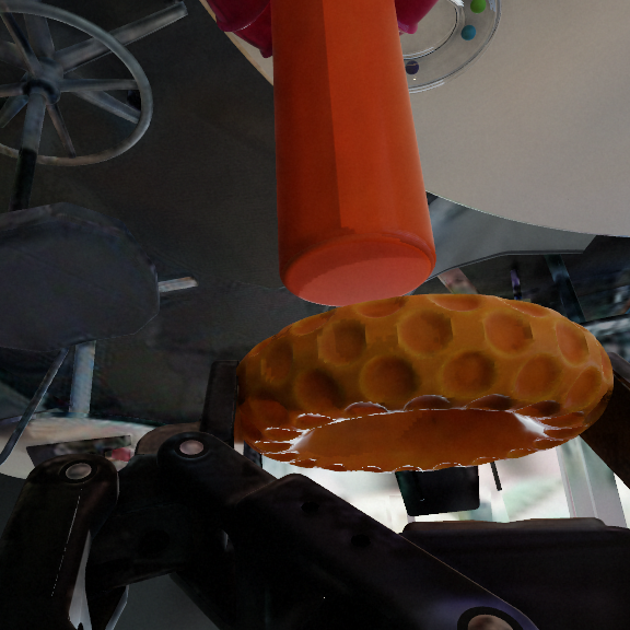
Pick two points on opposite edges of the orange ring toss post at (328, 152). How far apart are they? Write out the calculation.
True size ≈ 3.8 cm
Endpoints: (275, 154), (418, 149)
Size in pixels = √((418 − 275)² + (154 − 149)²) = 143 px
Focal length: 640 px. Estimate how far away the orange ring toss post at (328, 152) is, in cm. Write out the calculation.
Depth = focal length × true size / size in pixels = 640 × 3.8 / 143 = 17.0 cm
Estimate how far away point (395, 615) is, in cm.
7.1
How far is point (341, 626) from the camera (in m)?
0.08
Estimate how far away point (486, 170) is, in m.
0.45
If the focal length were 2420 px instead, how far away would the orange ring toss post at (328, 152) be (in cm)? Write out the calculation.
Depth = focal length × true size / size in pixels = 2420 × 3.8 / 143 = 64.3 cm
